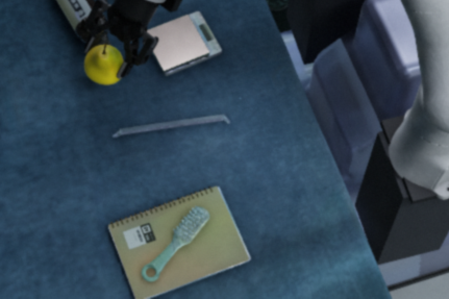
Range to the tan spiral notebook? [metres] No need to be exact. 2.0 meters
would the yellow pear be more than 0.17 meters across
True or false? False
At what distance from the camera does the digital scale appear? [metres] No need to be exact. 2.2 meters
